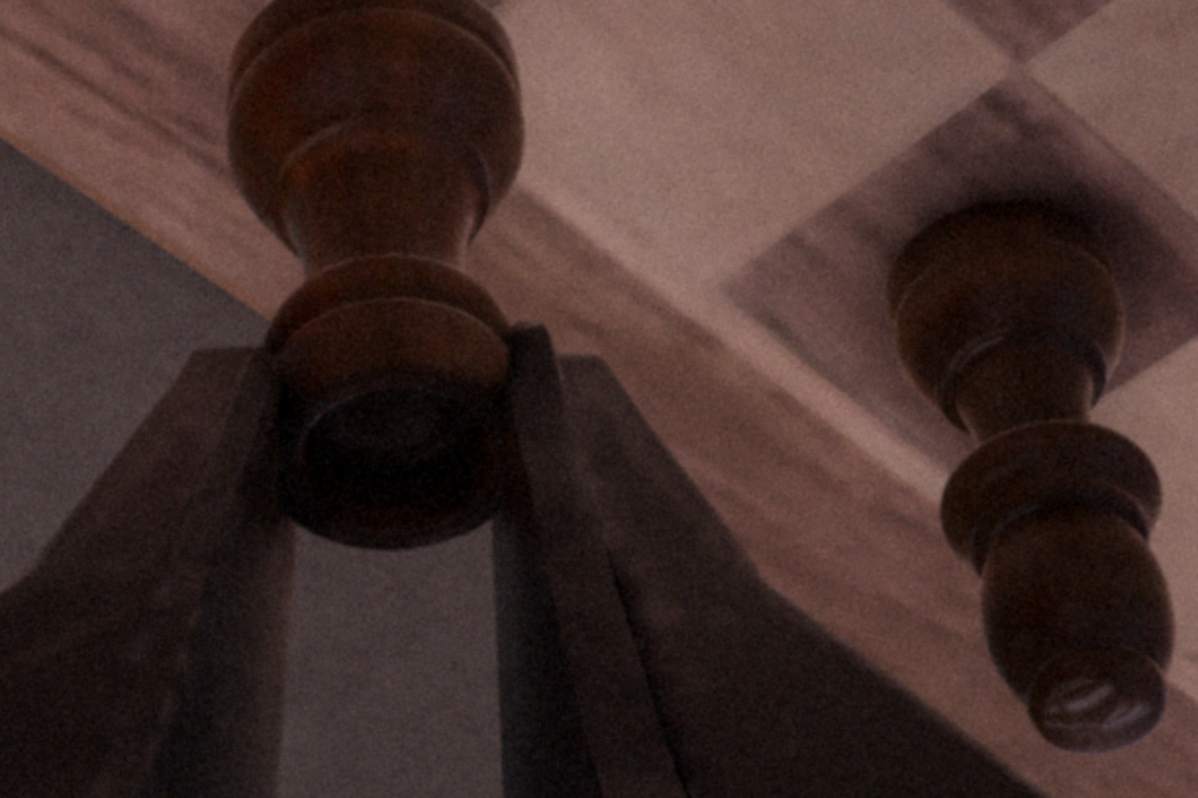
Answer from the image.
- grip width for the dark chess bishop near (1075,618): 1.4 cm
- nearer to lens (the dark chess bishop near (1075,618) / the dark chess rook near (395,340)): The dark chess rook
